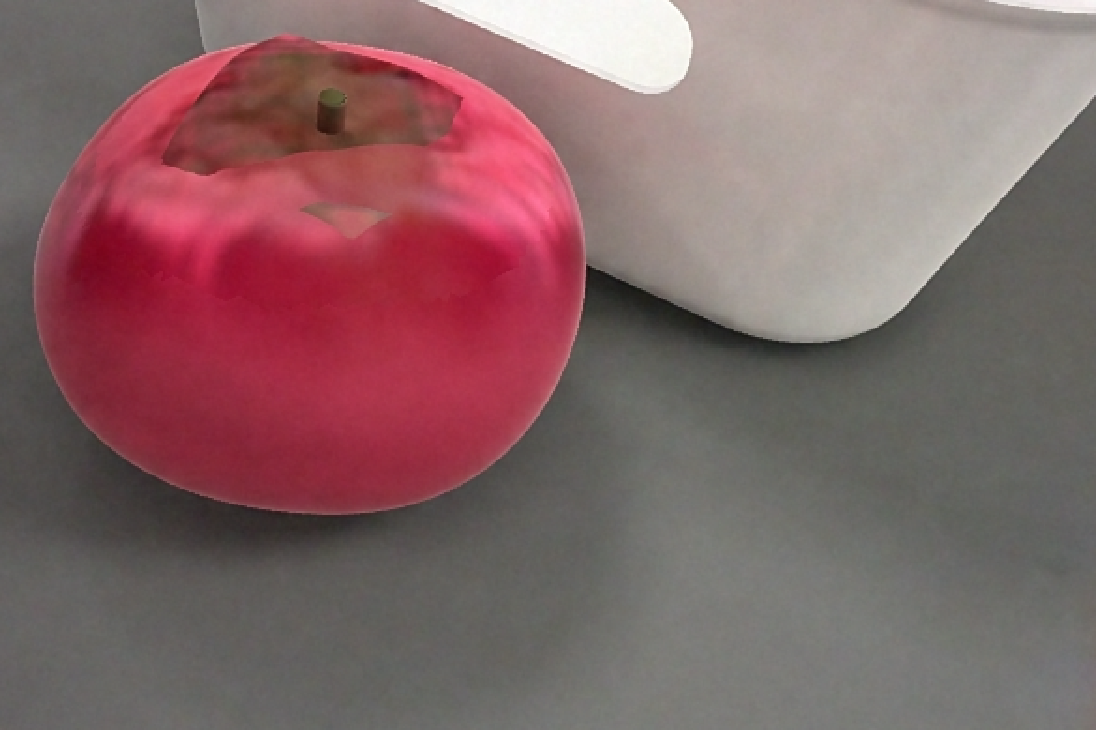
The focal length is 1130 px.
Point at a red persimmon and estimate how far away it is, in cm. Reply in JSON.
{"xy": [375, 193], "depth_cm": 15.4}
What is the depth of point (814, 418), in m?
0.221
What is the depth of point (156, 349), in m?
0.145
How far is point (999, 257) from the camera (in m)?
0.265
